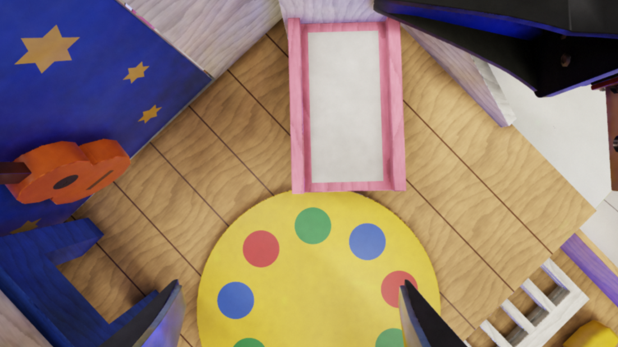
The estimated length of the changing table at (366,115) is 72 millimeters.
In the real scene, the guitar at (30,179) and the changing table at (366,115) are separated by 124 millimeters, point to point.
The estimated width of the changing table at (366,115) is 46 millimeters.
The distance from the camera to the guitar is 115 millimeters.
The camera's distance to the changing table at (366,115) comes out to 143 millimeters.
